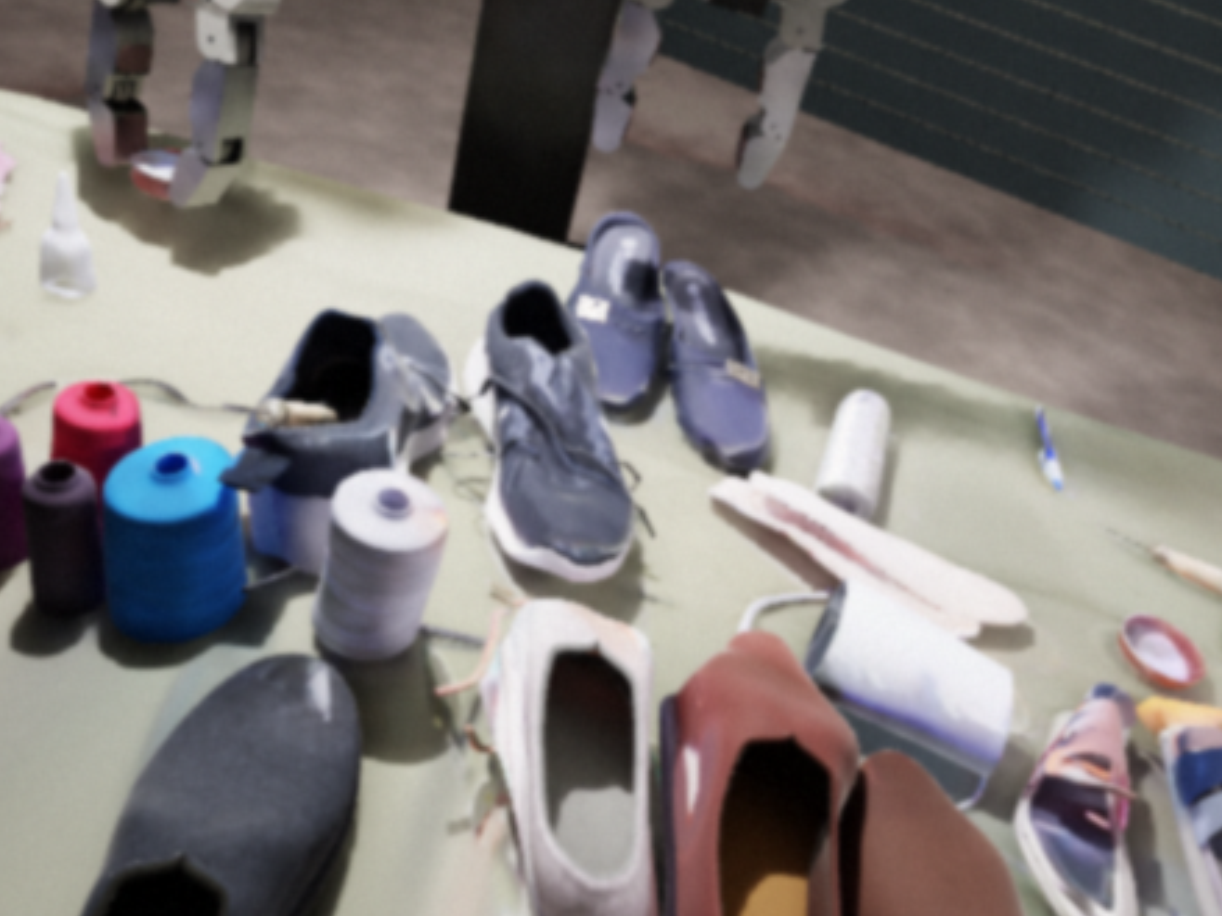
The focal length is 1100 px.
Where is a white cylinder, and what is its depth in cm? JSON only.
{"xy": [919, 680], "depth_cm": 66.2}
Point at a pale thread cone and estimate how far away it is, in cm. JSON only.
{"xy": [377, 561], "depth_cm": 54.8}
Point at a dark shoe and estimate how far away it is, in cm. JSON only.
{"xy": [212, 845], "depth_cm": 43.9}
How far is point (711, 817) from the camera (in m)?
0.526
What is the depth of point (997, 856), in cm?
58.4
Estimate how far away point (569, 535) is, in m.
0.672
